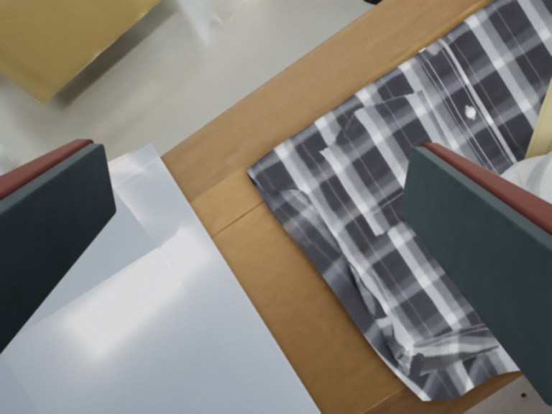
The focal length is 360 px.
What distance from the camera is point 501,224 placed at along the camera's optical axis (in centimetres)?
5.8

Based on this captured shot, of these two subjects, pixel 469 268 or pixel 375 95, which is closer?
pixel 469 268

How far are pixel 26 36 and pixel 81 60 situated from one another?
128mm

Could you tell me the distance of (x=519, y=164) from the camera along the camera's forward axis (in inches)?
14.15

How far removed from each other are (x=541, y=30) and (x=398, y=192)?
213mm

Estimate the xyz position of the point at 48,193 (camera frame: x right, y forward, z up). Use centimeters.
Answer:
(-4.2, 6.7, 0.2)

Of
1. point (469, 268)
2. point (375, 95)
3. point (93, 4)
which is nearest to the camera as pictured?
point (469, 268)

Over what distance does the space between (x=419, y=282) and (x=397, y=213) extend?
74 millimetres

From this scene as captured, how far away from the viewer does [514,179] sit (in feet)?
1.175

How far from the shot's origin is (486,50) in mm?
362

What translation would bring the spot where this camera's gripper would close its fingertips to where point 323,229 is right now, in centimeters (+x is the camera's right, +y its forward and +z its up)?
(5.5, 26.7, -3.7)

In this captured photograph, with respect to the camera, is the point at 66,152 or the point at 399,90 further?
the point at 399,90

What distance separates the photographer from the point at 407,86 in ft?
1.197

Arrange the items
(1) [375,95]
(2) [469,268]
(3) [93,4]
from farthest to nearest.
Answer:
(3) [93,4], (1) [375,95], (2) [469,268]

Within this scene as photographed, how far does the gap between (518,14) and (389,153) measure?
0.614 feet

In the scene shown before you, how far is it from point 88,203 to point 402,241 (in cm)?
33.5

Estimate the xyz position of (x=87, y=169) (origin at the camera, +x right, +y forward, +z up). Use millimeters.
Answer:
(-43, 82, 8)

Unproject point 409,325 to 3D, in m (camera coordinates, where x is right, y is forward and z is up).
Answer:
(0.137, 0.368, -0.121)

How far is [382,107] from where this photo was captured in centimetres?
36.6

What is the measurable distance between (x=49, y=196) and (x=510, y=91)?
424mm

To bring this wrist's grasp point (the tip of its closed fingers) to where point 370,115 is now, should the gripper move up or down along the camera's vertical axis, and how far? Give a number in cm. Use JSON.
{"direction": "up", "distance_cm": 8.0}

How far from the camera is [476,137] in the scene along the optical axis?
367mm

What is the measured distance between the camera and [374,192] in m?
0.365

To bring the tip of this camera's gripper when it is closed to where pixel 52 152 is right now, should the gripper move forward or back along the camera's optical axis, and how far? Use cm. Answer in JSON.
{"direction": "back", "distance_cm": 2.8}

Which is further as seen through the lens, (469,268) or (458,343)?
(458,343)

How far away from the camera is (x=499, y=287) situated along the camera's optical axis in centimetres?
5.8

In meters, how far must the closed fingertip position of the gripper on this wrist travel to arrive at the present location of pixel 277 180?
0.263
